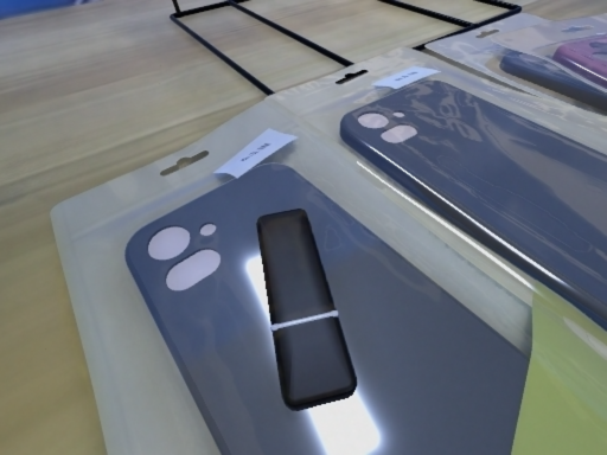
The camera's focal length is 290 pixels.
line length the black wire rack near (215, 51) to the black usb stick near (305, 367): 24 cm.
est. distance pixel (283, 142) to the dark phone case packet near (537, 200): 11 cm.
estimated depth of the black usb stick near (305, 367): 7 cm.
